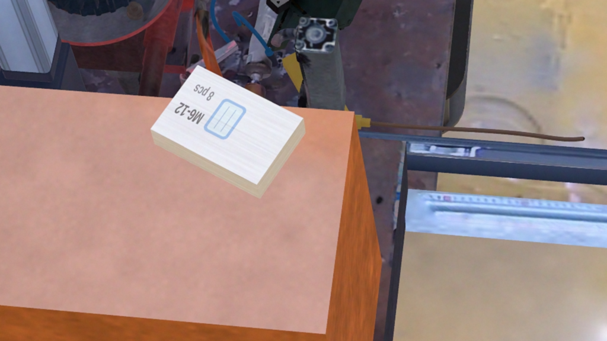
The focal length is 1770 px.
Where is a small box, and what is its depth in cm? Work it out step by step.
Location: (236, 152)
Opposite edges: (171, 100), (286, 160)
Size in pixels = sqrt((286 - 171)^2 + (160 - 100)^2) = 130 px
Physical size: about 13.2 cm
Distance from the camera = focal length * physical size / size in pixels = 1770 * 13.2 / 130 = 179.7 cm
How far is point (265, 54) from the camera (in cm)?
237.6
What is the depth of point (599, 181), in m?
2.29
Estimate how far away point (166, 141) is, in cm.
176.9
